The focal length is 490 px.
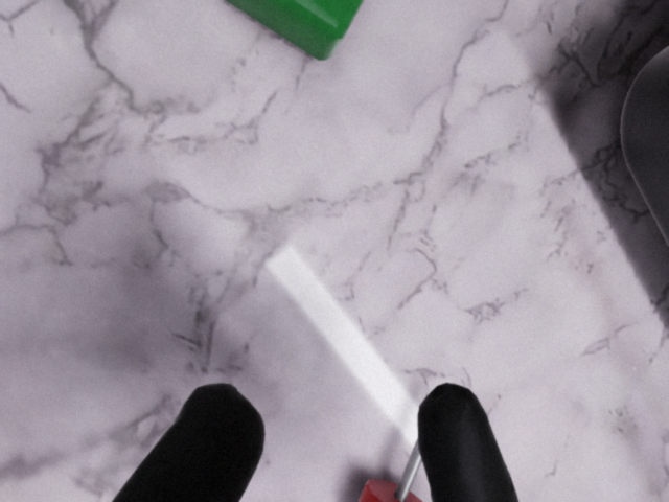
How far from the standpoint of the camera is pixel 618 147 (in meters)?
0.240

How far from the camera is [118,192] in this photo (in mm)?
193

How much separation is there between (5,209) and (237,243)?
8.7cm

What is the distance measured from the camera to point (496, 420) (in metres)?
0.234

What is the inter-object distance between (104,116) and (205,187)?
1.82 inches

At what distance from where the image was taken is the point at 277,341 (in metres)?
0.210

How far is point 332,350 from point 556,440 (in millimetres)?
124

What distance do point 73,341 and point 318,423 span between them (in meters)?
0.106

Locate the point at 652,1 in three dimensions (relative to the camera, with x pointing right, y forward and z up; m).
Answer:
(0.155, 0.239, 0.122)

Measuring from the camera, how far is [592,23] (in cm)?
23.3

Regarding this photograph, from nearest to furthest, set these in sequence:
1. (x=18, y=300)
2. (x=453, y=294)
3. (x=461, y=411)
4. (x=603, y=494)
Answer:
(x=461, y=411)
(x=18, y=300)
(x=453, y=294)
(x=603, y=494)

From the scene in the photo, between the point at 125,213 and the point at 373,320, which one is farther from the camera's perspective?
the point at 373,320

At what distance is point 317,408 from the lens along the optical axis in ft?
0.706

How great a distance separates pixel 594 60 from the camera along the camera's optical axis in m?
0.234

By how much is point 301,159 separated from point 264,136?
1.8cm

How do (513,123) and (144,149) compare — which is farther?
(513,123)

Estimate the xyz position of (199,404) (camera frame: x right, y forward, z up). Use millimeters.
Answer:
(-32, 116, -36)

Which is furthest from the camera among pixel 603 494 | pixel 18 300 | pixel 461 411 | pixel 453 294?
pixel 603 494

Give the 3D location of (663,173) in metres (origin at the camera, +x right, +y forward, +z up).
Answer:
(0.142, 0.212, 0.034)

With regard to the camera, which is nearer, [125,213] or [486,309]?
[125,213]

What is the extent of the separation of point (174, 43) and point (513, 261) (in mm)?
176

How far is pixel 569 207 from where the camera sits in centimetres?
23.6

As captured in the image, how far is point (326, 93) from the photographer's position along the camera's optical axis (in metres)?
0.208
